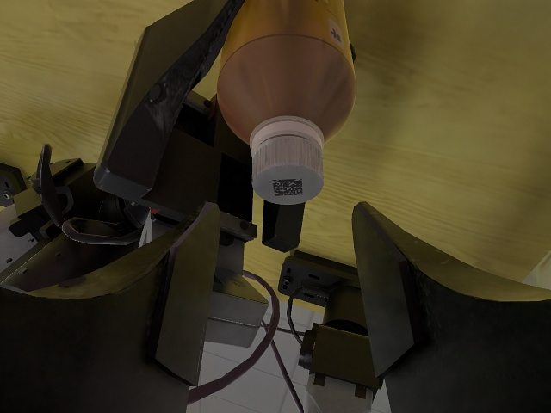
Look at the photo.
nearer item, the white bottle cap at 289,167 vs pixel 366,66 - the white bottle cap at 289,167
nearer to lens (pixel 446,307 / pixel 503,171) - pixel 446,307
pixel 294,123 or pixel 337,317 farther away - pixel 337,317
